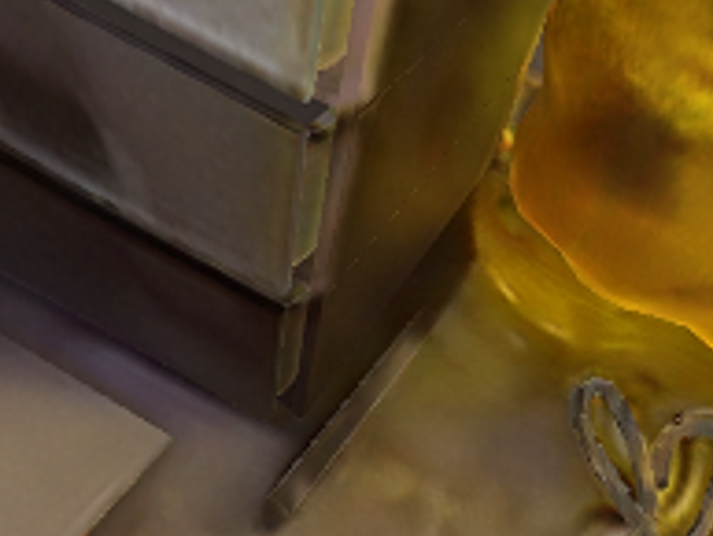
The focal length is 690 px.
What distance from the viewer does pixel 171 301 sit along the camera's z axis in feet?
0.612

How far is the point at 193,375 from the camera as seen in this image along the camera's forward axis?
20.9 centimetres

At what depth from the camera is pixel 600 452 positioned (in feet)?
0.648

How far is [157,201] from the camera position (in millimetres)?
162

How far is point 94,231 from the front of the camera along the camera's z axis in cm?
18.3

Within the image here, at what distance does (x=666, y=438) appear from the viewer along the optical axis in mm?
202

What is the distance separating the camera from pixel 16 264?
220mm

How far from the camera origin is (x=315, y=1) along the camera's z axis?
0.106m

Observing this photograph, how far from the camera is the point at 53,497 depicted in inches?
7.45
